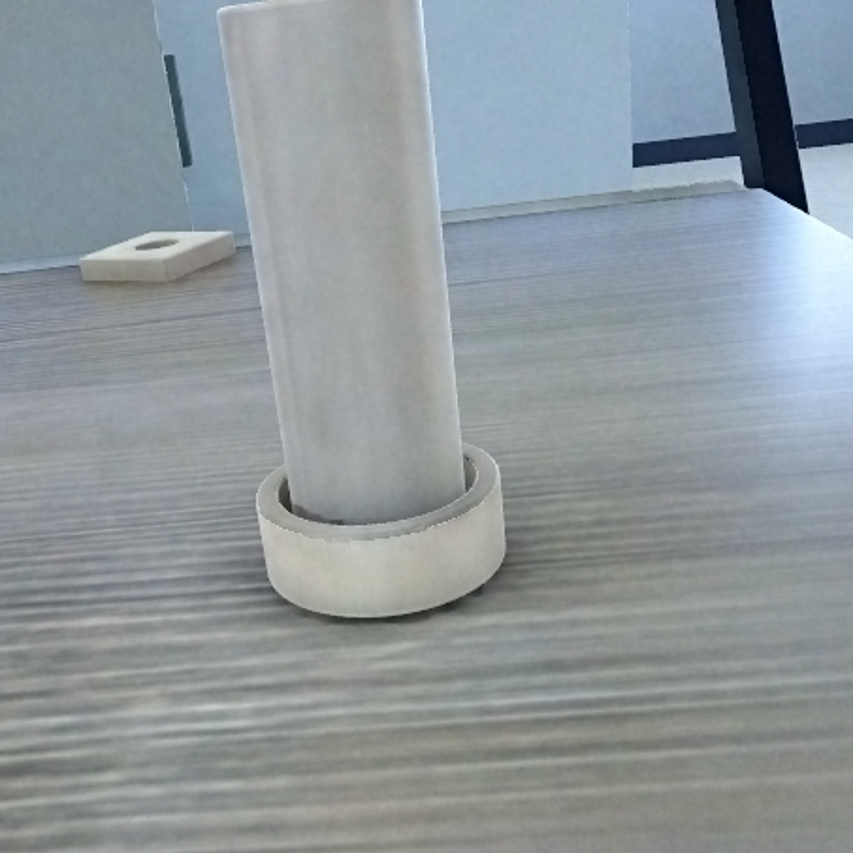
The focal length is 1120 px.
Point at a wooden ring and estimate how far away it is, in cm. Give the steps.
Position in the image: (475, 530)
Edge pixels: (264, 548), (502, 520)
Apparent size = sqrt((502 - 264)**2 + (548 - 520)**2) = 240 px
Actual size ~ 3.9 cm
Distance from the camera = focal length * actual size / apparent size = 1120 * 3.9 / 240 = 18.2 cm
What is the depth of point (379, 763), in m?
0.14
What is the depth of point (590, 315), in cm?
31.4
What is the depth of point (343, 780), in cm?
14.0
